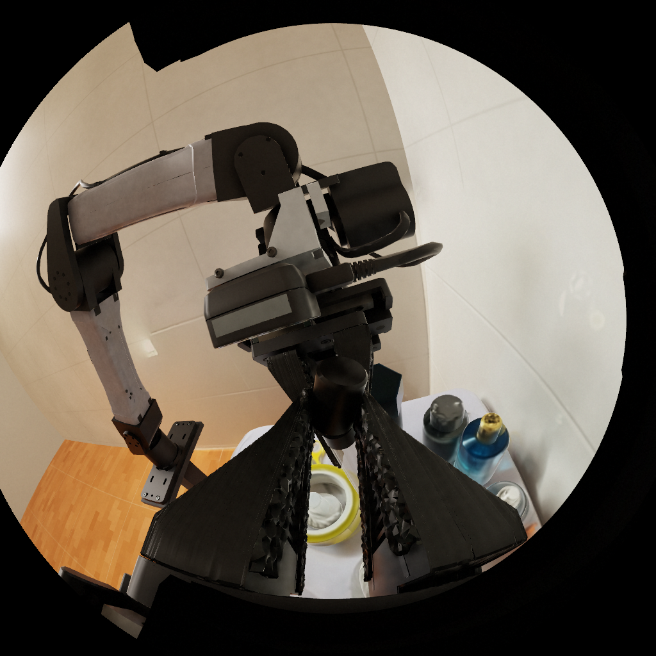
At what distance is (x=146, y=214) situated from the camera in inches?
6.53

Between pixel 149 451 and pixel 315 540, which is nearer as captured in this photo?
pixel 315 540

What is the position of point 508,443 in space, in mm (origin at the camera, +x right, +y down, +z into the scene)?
(198, 127, 206)

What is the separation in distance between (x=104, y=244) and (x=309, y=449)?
33.3cm

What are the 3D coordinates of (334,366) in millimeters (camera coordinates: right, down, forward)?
(2, 13, 86)

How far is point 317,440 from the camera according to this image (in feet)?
1.262

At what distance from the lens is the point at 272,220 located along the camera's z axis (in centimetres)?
19.4

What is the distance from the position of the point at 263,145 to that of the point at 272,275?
0.124m

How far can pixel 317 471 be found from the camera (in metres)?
0.305

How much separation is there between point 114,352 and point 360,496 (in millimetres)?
334

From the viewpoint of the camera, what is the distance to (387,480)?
0.044 meters

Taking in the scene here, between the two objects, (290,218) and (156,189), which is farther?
(156,189)

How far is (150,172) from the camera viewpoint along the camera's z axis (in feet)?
0.477

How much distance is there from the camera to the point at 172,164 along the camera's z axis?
144mm

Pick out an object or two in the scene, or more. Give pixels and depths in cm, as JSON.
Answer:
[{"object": "black cap", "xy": [341, 393], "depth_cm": 7.8}]

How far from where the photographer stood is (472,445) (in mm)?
222

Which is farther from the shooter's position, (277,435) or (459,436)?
(459,436)
